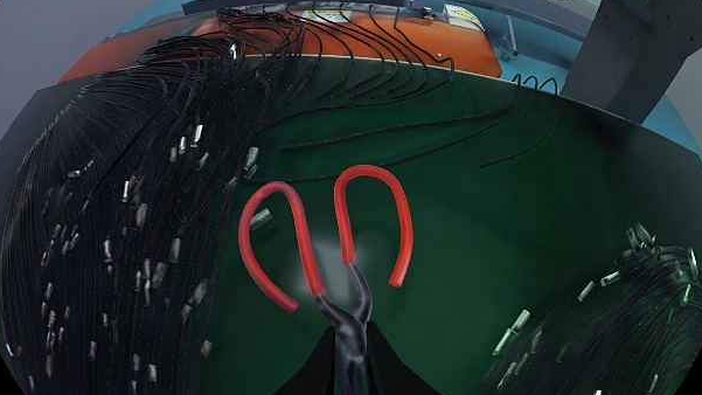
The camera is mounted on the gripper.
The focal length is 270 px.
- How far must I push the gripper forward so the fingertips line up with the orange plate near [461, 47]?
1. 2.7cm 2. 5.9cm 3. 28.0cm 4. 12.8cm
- 3.
